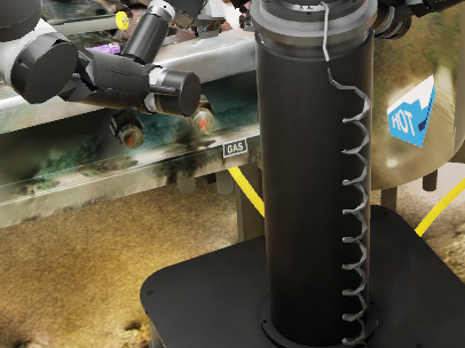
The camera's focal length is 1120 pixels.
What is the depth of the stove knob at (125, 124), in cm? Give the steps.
Actual size ≈ 7.7 cm
Opposite edges: (118, 112), (138, 147)
Size in the image = √((138 - 118)² + (147 - 112)²) = 40 px
Depth = focal length × actual size / size in the image = 1120 × 7.7 / 40 = 215.6 cm
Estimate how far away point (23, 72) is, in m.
1.43
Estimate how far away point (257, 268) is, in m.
2.06
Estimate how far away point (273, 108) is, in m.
1.61
